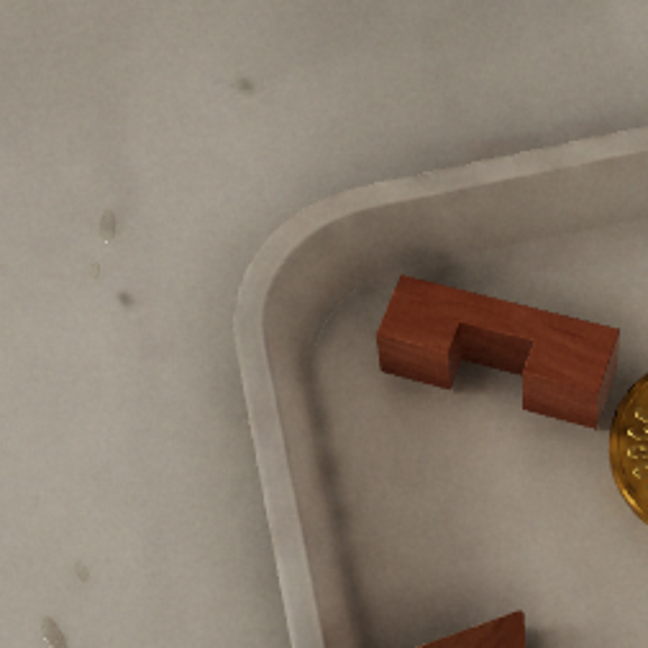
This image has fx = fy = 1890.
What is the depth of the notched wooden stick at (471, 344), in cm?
29.5
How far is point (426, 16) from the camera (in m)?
0.350
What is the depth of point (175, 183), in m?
0.339
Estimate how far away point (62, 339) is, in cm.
32.6
